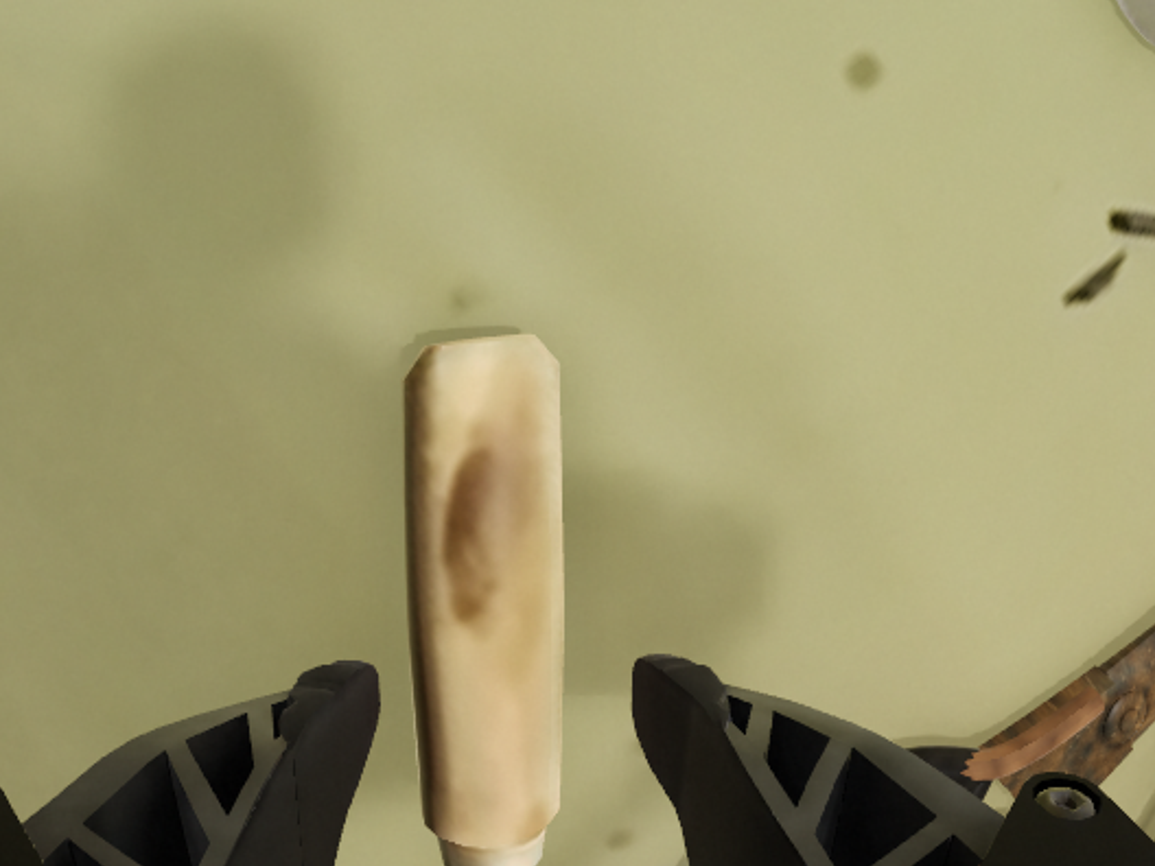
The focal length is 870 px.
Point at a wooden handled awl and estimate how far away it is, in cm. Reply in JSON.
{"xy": [491, 460], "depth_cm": 11.6}
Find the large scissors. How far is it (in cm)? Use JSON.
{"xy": [1118, 709], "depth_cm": 15.0}
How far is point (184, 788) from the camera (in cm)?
7.2
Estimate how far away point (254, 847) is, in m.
0.068
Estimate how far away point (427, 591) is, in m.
0.124
